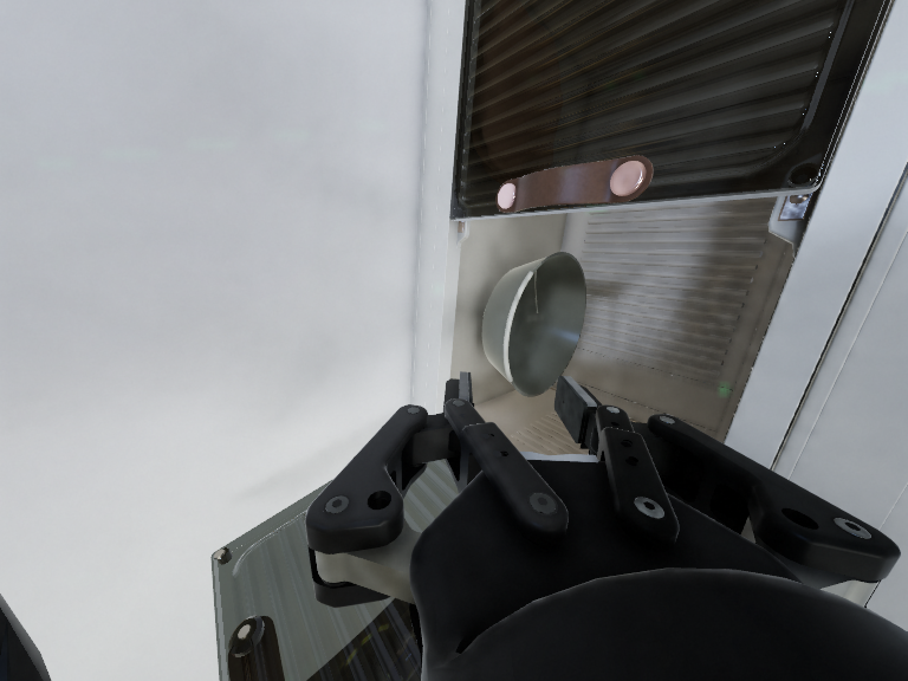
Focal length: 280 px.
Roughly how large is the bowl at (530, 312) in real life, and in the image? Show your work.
Physical size ≈ 16.6 cm
Edges: (512, 384), (555, 253)
Apparent size = √((555 − 512)² + (384 − 253)²) = 138 px
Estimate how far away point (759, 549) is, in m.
0.063
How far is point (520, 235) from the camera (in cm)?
37.3
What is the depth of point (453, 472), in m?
0.110
